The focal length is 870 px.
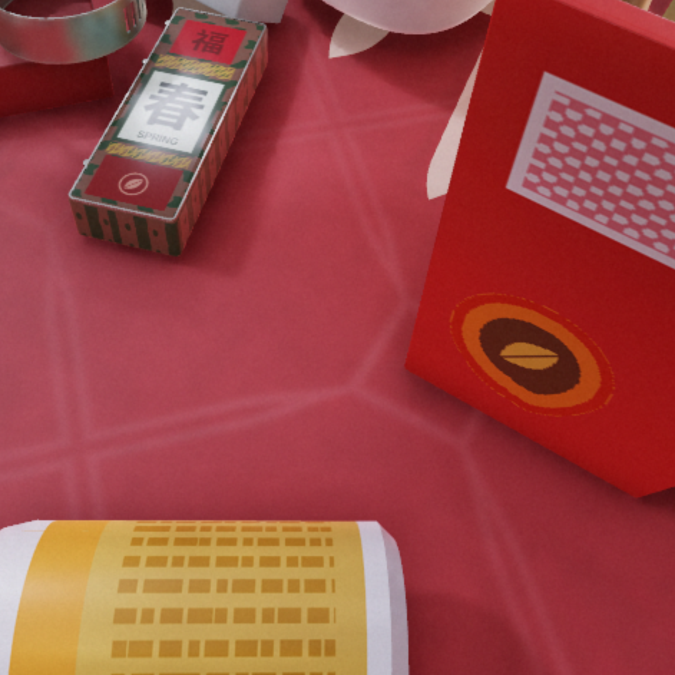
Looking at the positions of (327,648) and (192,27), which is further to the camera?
(192,27)

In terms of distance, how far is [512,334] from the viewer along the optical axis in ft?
0.487

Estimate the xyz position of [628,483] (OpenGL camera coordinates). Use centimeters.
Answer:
(5.4, -2.7, -16.4)

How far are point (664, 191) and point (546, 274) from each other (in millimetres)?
27

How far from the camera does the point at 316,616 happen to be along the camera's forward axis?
0.377ft

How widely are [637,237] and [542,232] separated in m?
0.014

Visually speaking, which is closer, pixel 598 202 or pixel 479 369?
pixel 598 202

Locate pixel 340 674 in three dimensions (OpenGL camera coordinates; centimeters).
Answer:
(0.0, -4.2, -11.3)

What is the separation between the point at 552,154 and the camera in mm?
113

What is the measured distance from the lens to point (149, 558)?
0.119 m

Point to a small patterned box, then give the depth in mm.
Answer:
(161, 126), 190 mm

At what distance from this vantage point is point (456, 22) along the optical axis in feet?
0.732

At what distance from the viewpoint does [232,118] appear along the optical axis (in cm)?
20.0

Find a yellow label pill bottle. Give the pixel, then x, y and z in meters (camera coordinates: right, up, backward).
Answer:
[15,668], at (-0.040, -0.041, -0.110)

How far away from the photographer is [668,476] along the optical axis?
6.10 inches

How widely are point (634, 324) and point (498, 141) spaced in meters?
0.036

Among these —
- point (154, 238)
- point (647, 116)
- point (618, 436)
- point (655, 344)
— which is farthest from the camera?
point (154, 238)

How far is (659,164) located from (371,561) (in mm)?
64

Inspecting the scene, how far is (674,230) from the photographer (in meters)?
0.112
